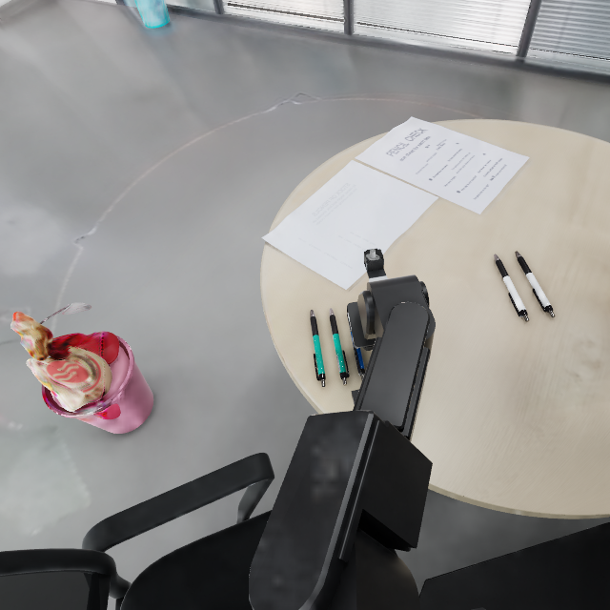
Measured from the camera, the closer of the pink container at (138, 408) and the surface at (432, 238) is the surface at (432, 238).
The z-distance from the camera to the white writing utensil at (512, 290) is 0.734 m.
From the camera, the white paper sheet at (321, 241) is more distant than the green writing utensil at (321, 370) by 0.170 m.
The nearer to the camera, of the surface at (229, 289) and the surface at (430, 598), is the surface at (430, 598).
